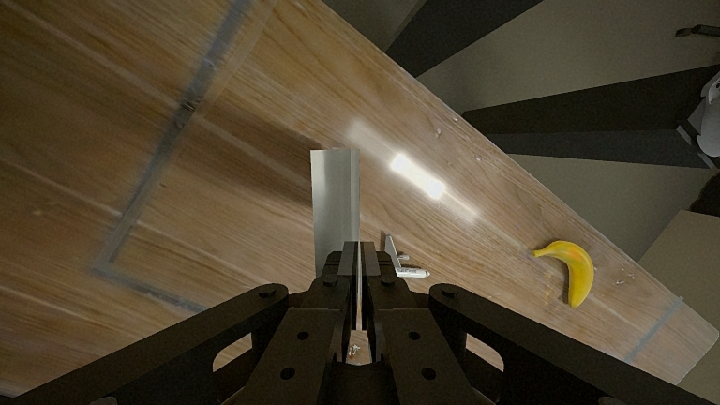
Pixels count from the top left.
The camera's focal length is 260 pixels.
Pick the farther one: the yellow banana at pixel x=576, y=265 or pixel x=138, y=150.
the yellow banana at pixel x=576, y=265
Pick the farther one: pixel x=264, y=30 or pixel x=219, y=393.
pixel x=264, y=30
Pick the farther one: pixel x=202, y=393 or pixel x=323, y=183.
pixel x=323, y=183
